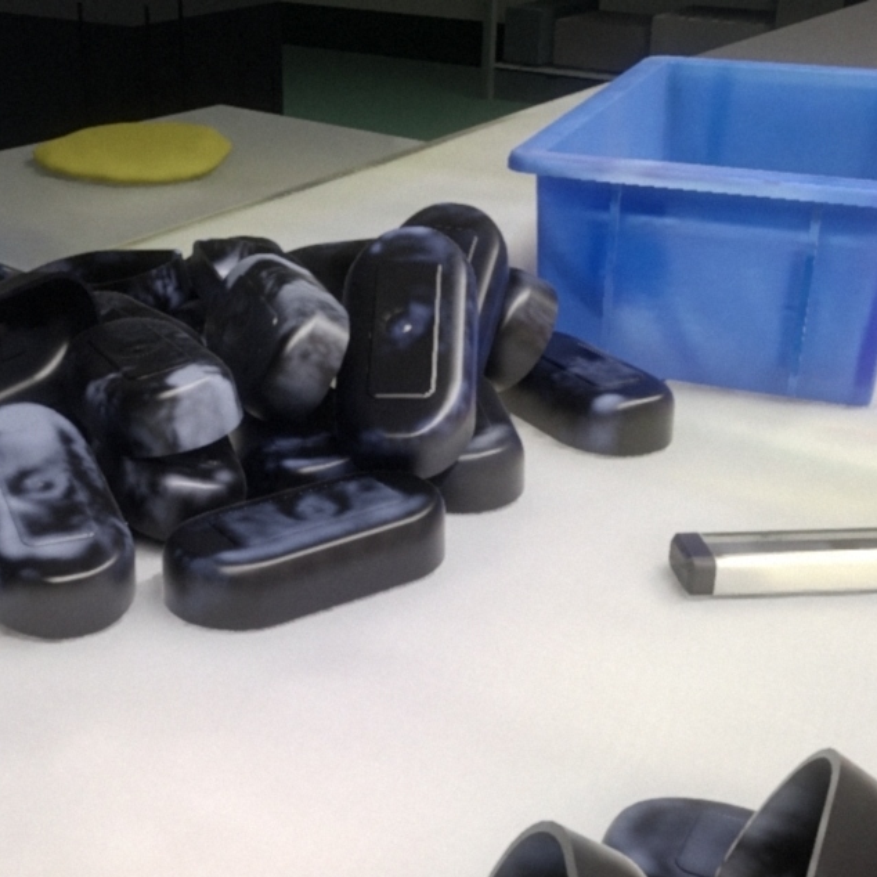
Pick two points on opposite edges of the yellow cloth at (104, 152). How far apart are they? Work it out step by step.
Actual span: about 12.0 cm
Edge pixels: (33, 152), (229, 152)
Span in pixels = 229 - 33 = 196 px
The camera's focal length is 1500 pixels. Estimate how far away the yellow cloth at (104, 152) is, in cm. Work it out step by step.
Depth = focal length * actual span / span in pixels = 1500 * 12.0 / 196 = 91.8 cm
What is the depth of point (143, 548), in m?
0.29
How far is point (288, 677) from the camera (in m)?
0.25
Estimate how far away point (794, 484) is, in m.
0.32
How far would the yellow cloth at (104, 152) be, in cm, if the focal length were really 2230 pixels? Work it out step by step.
Depth = focal length * actual span / span in pixels = 2230 * 12.0 / 196 = 136.5 cm
